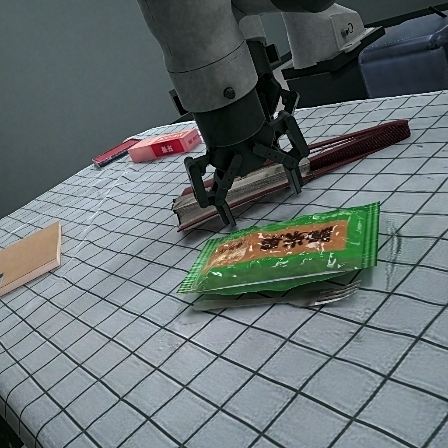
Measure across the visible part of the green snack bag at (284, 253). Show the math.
Physical span ≈ 19.7 cm
Opposite edges: (186, 274), (378, 235)
Apparent span = √((378 − 186)² + (274 − 235)²) = 196 px
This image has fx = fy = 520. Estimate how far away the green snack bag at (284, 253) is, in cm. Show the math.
Distance from the camera = focal length × physical span / apparent span = 520 × 19.7 / 196 = 52.3 cm
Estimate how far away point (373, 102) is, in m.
0.86
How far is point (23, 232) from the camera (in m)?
1.05
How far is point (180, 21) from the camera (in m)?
0.48
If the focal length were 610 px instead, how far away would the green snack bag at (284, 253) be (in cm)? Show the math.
Distance from the camera = focal length × physical span / apparent span = 610 × 19.7 / 196 = 61.3 cm
